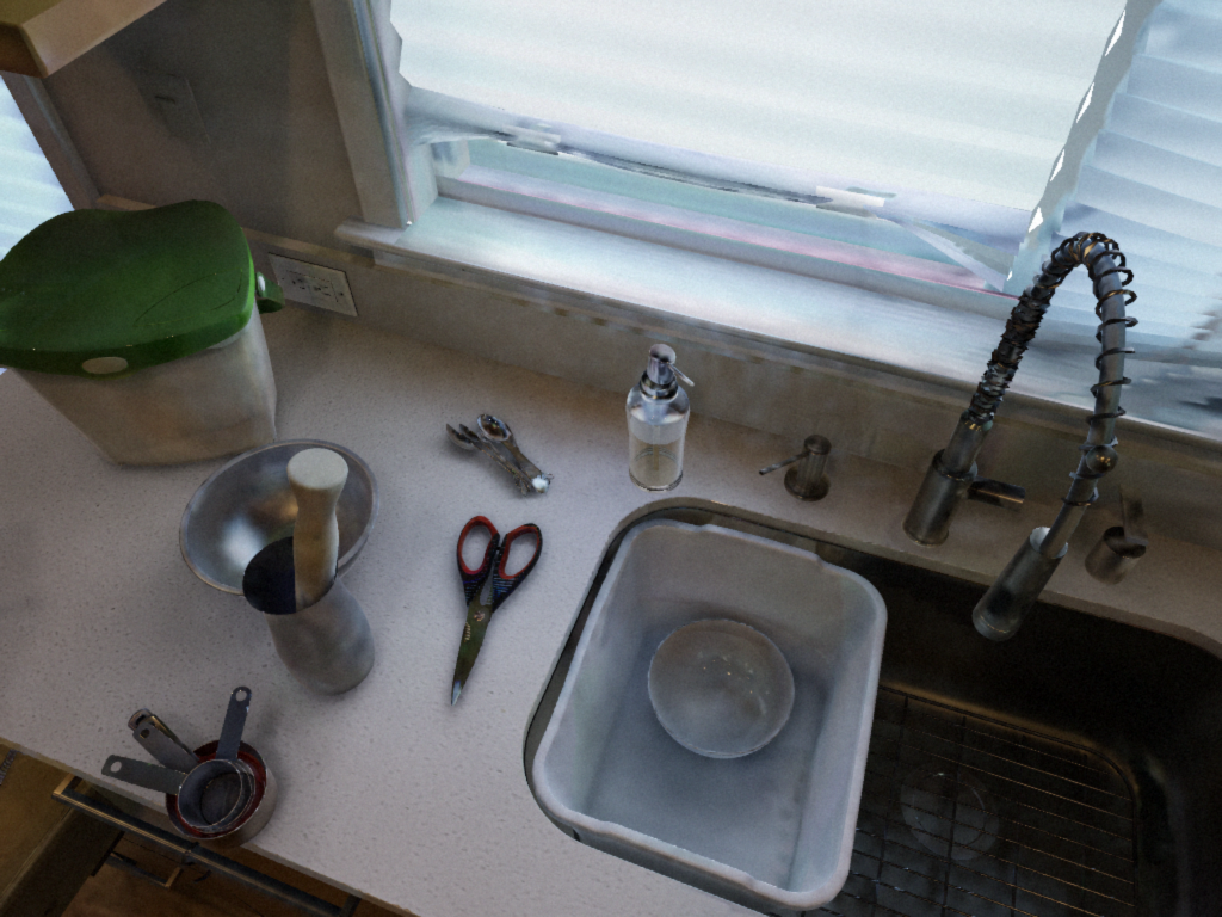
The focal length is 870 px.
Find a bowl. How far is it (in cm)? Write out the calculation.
Location: (701, 683)
Edges: (688, 622), (753, 752)
Size in the image = √((753 - 688)² + (752 - 622)²) = 145 px
Physical size ≈ 16.6 cm
Distance from the camera = focal length × physical size / size in the image = 870 × 16.6 / 145 = 99.6 cm
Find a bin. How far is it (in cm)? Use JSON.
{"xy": [183, 313], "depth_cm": 87.1}
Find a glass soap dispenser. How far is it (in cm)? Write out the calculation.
Location: (654, 402)
Edges: (626, 414), (687, 422)
Size in the image = √((687 - 626)² + (422 - 414)²) = 62 px
Physical size ≈ 6.5 cm
Distance from the camera = focal length × physical size / size in the image = 870 × 6.5 / 62 = 91.2 cm
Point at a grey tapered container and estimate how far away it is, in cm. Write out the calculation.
Location: (321, 645)
Edges: (272, 638), (350, 593)
Size in the image = √((350 - 272)² + (638 - 593)²) = 90 px
Physical size ≈ 7.6 cm
Distance from the camera = focal length × physical size / size in the image = 870 × 7.6 / 90 = 73.5 cm
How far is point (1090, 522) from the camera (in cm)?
97.5
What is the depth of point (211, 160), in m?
1.083
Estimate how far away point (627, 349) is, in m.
1.043
